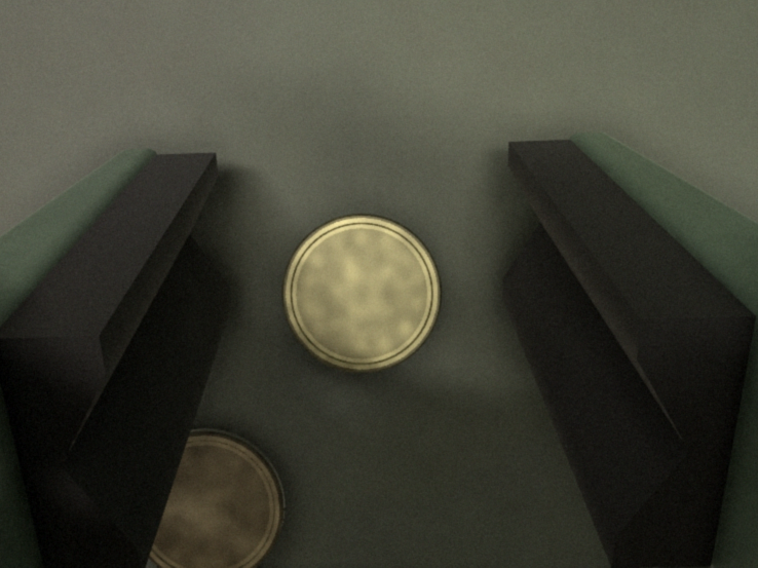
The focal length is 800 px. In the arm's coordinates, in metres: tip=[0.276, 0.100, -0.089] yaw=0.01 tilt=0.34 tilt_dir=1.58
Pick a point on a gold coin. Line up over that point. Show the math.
Gold coin: at (349, 291)
Spot straight below the gripper: (363, 227)
Offset right in the image ≈ -0.003 m
Offset up in the image ≈ -0.009 m
Image right, in the arm's axes = (cos(yaw), sin(yaw)) = (cos(0.01), sin(0.01)) = (1.000, 0.010)
Image up, in the arm's axes = (-sin(yaw), cos(yaw)) = (-0.010, 1.000)
Move = offset right × image right + offset up × image up = -0.003 × (1.000, 0.010) + (-0.009) × (-0.010, 1.000) = (-0.003, -0.009) m
Target = tip + move = (0.276, 0.100) + (-0.003, -0.009) = (0.273, 0.091) m
Length of the move = √((-0.003)² + (-0.009)²) = 0.009 m
Lined up before the move (within 0.02 m)? 0.009 < 0.02, so yes
